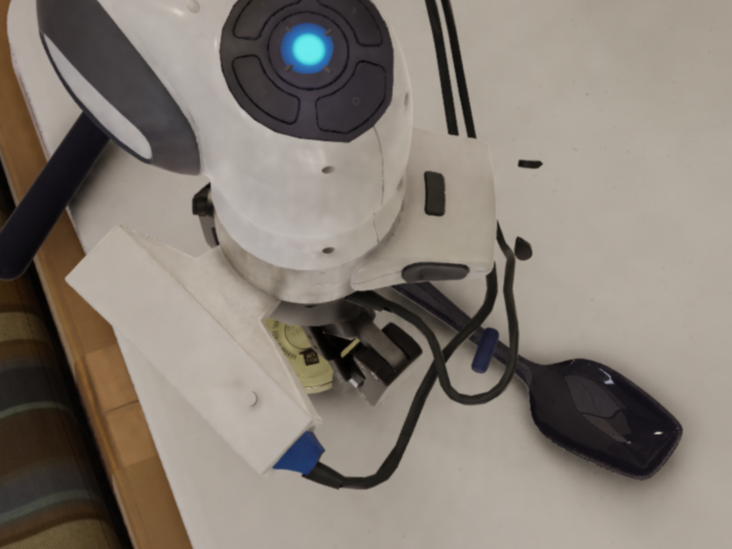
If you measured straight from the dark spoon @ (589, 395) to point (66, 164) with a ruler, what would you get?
31.8 cm
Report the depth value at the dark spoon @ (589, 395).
112.8 cm
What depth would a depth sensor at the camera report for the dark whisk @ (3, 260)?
113.1 cm
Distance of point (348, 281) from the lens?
93.0 cm
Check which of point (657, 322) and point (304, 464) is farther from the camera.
point (657, 322)
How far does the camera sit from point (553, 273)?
115.8 cm
